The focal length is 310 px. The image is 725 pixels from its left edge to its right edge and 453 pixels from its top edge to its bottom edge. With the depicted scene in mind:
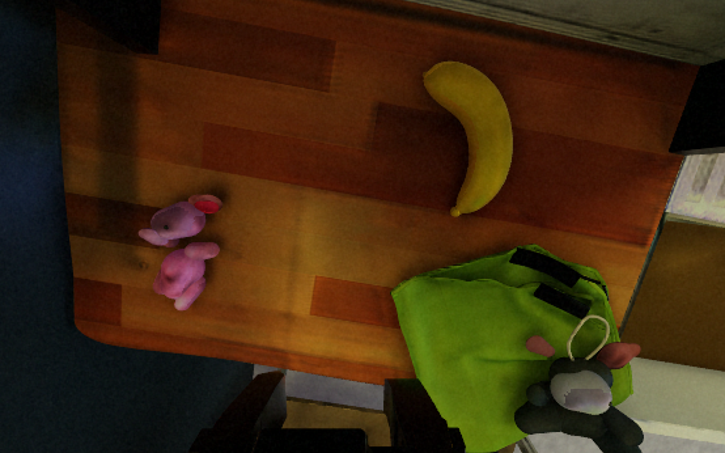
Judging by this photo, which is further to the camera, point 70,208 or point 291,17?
point 70,208

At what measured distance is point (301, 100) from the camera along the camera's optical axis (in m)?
0.19

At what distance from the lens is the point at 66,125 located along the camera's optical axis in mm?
193

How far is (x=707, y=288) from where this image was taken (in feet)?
1.04

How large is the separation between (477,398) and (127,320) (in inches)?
9.97

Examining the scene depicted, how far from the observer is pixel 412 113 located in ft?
0.63

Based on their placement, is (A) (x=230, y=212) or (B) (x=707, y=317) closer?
(A) (x=230, y=212)

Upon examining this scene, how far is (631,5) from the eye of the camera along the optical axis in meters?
0.15

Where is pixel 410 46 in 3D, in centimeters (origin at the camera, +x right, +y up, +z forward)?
(2.9, 10.7, 18.5)

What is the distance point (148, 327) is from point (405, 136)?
22.2 centimetres

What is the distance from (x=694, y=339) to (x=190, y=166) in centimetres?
50.3

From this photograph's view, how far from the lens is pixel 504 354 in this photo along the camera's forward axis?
0.21 metres

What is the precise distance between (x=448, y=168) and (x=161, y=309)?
0.22 metres

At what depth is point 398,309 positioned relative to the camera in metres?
0.20

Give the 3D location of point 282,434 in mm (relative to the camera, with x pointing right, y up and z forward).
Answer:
(-21, -53, 79)

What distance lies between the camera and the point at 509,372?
22.0cm

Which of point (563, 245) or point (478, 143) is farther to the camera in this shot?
point (563, 245)

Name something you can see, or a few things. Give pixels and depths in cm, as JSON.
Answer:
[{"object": "yellow banana", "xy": [488, 111], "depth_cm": 16.8}, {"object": "grey mouse toy", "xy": [572, 390], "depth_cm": 18.2}, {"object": "pink plush toy", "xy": [183, 279], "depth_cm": 19.2}]
